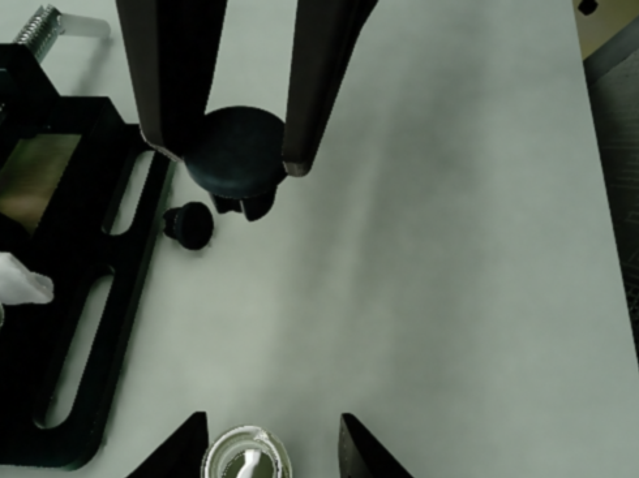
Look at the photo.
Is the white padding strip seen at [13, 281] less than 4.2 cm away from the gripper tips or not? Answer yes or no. No.
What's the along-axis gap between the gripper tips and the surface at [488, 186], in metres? 0.098 m or so.
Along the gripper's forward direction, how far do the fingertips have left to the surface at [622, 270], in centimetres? 8.9 cm ahead.
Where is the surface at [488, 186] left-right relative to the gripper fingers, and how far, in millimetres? Looks like 93 mm to the right.
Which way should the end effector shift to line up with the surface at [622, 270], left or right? Right, that's it.
